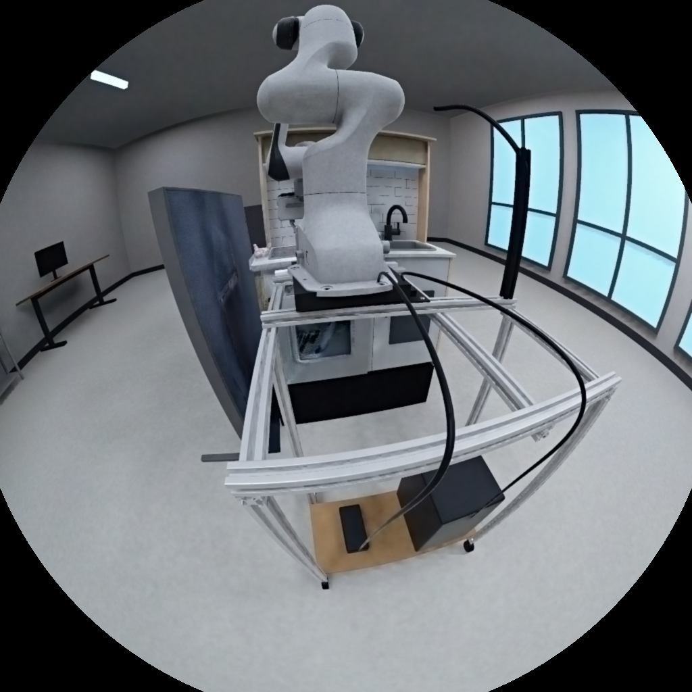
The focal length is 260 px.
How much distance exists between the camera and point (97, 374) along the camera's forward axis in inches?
51.23

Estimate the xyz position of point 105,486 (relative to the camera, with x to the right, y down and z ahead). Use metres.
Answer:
(-1.049, 0.611, 0.647)

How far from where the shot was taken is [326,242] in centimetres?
34.0

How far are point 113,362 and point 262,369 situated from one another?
81.53 inches

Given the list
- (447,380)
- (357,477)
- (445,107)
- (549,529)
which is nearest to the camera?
(357,477)

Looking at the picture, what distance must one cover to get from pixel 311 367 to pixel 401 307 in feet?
1.881

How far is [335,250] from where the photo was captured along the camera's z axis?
1.108ft

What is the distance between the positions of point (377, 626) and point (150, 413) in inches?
53.21

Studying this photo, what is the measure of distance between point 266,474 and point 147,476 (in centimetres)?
106.9

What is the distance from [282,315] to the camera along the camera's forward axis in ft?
1.179

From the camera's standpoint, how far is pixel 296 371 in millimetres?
897

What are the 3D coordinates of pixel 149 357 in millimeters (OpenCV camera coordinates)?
(-1426, 86, 1494)

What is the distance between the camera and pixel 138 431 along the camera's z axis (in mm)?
940

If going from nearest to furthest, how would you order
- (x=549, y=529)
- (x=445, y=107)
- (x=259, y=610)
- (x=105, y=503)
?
(x=445, y=107) < (x=259, y=610) < (x=549, y=529) < (x=105, y=503)

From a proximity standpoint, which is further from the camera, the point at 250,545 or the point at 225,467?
the point at 225,467

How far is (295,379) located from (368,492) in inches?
18.89

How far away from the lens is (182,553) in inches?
20.66

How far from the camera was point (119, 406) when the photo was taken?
41.98 inches

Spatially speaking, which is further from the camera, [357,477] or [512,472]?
[512,472]

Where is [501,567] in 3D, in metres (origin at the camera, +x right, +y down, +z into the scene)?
(0.480, 0.682, 0.478)

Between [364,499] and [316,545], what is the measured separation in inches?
7.93

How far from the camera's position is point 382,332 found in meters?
0.890

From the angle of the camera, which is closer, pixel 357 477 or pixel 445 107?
pixel 357 477
